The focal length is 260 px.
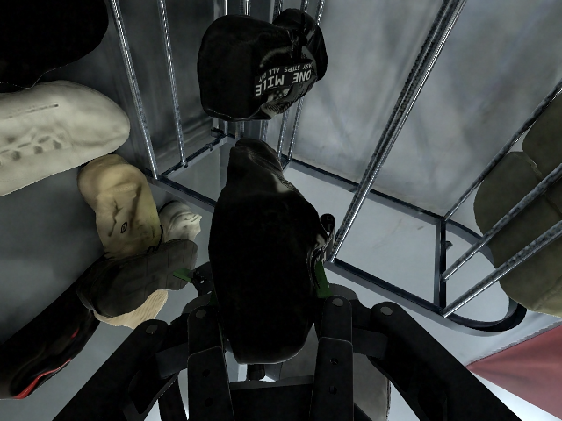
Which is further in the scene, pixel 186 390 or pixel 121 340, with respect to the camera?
pixel 186 390

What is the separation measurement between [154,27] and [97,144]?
0.186 metres

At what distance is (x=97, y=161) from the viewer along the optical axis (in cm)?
35.0

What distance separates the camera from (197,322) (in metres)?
0.105

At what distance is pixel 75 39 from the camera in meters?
0.265

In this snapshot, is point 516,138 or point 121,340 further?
point 121,340

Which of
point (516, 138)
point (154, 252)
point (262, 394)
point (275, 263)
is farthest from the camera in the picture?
point (154, 252)

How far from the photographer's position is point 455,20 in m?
0.171

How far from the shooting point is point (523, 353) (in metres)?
0.610

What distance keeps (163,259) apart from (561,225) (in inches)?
20.89

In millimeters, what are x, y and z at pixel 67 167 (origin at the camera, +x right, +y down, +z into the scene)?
(-254, -52, 306)

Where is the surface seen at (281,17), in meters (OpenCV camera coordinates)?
(0.000, -0.198, 0.264)

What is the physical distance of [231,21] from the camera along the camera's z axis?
7.67 inches

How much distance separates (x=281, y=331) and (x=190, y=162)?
0.446 metres

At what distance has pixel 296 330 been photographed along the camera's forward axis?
0.372 feet

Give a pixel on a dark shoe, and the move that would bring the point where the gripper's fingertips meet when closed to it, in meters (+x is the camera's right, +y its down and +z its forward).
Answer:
(113, 282), offset (-0.237, 0.070, 0.218)

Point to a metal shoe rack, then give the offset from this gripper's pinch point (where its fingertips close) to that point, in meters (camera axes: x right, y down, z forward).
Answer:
(485,329), offset (0.281, 0.125, 0.189)

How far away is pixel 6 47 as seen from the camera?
21.8 cm

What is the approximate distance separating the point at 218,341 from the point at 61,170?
0.326 m
